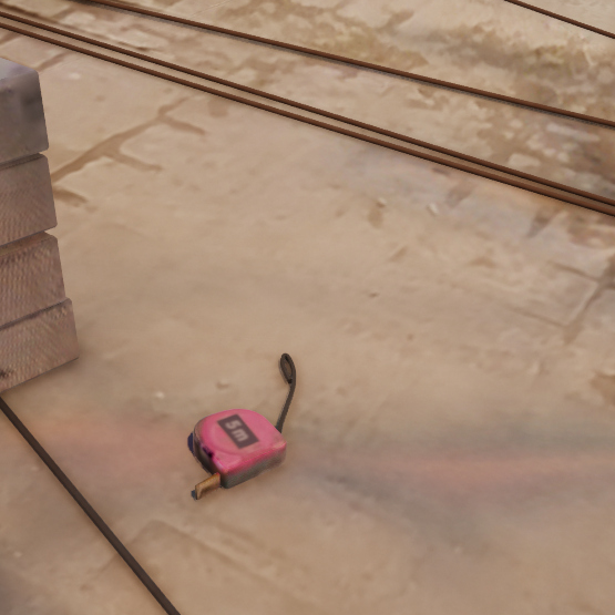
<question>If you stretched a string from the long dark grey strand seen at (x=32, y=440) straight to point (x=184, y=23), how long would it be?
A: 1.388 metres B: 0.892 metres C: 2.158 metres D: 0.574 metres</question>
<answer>B: 0.892 metres</answer>
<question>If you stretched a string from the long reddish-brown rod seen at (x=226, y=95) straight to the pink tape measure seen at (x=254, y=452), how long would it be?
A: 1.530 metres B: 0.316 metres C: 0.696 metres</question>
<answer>C: 0.696 metres</answer>
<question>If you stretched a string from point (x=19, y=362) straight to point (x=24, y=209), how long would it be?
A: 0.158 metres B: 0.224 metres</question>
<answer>A: 0.158 metres</answer>
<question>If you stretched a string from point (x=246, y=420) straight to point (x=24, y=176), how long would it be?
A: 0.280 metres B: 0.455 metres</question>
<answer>A: 0.280 metres</answer>
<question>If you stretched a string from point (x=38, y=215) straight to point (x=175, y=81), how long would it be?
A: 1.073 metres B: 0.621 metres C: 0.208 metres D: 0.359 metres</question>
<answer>B: 0.621 metres</answer>
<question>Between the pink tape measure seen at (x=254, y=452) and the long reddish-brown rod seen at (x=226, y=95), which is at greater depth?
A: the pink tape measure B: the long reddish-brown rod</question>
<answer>B: the long reddish-brown rod</answer>
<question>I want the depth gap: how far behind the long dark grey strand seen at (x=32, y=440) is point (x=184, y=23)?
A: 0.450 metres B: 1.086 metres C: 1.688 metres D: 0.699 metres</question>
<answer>D: 0.699 metres</answer>
